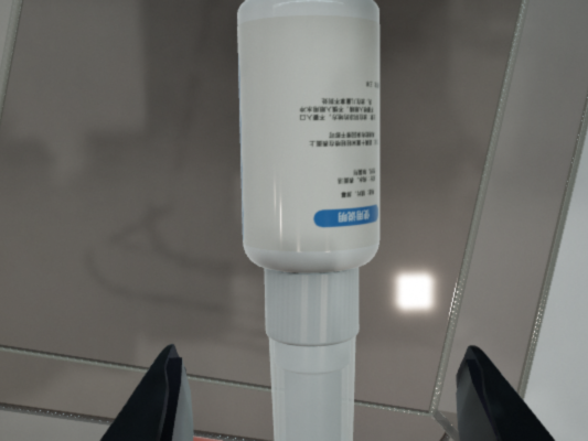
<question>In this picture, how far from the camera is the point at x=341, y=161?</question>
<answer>5.4 in.</answer>
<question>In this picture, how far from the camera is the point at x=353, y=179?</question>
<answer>5.4 in.</answer>
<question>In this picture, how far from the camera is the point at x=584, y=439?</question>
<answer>9.8 in.</answer>
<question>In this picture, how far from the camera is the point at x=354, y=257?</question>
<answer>5.5 in.</answer>
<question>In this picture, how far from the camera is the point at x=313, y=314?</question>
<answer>5.6 in.</answer>
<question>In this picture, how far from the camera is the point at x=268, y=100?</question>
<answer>5.4 in.</answer>
